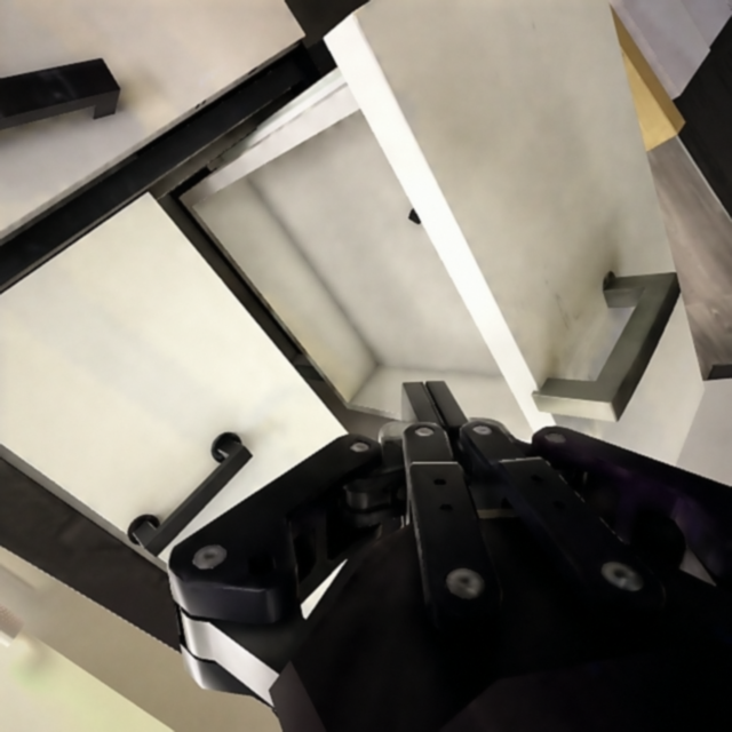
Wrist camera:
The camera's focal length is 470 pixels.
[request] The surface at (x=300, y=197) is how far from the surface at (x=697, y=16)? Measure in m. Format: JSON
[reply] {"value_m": 0.665}
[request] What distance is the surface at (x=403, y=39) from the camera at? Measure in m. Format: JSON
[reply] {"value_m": 0.148}
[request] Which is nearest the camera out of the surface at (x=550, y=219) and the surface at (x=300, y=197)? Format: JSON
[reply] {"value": "surface at (x=550, y=219)"}
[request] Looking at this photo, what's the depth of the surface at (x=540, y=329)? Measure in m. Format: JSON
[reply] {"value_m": 0.209}
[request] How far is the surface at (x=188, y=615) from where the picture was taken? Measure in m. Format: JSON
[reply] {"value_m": 0.083}
